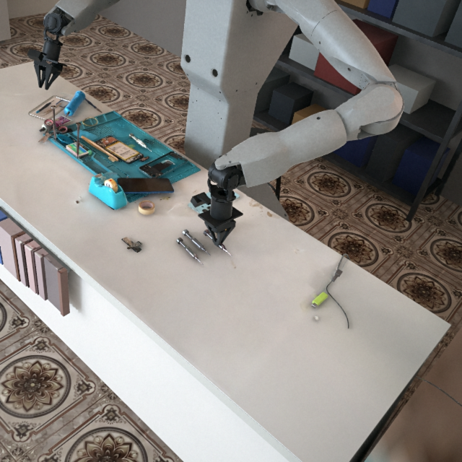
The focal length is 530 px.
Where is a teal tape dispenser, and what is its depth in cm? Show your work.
Location: (99, 186)
Opposite edges: (91, 179), (125, 204)
Size in the image = √((125 − 91)² + (204 − 179)²) = 42 px
Actual size ≈ 12.5 cm
Distance from the camera = focal length × actual size ÷ size in the image = 530 × 12.5 ÷ 42 = 157.7 cm
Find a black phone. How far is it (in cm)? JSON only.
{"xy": [134, 188], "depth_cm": 159.8}
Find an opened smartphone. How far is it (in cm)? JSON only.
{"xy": [105, 142], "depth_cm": 178.1}
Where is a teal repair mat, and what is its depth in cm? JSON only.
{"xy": [117, 168], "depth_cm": 169.3}
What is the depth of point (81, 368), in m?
1.989
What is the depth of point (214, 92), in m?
1.746
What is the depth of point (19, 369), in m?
1.947
